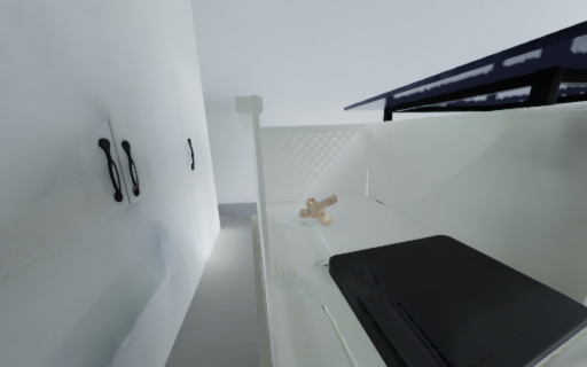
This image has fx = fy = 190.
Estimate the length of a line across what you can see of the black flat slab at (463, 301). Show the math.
True span ≈ 21.6 cm
Edge pixels: (346, 301), (577, 301)
Apparent span = 577 - 346 = 231 px
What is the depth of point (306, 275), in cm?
24.9
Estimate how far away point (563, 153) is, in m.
0.194
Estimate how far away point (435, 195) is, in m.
0.342
